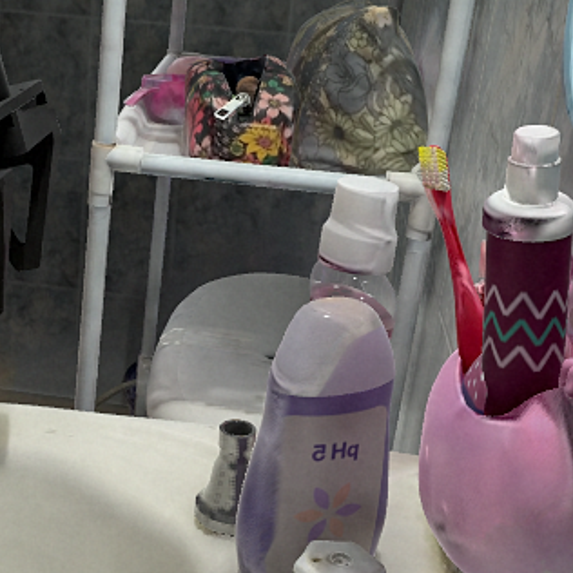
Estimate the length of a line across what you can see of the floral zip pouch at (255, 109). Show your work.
Actual size ≈ 9.0 cm
Edge pixels: (185, 105), (298, 112)
Apparent size = √((298 − 185)² + (112 − 105)²) = 113 px
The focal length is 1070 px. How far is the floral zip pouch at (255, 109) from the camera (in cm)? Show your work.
Depth = focal length × actual size ÷ apparent size = 1070 × 9.0 ÷ 113 = 85.2 cm
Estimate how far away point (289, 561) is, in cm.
53.3
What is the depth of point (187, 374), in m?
0.993
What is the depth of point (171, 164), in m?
0.785
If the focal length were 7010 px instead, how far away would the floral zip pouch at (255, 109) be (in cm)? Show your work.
Depth = focal length × actual size ÷ apparent size = 7010 × 9.0 ÷ 113 = 558.3 cm
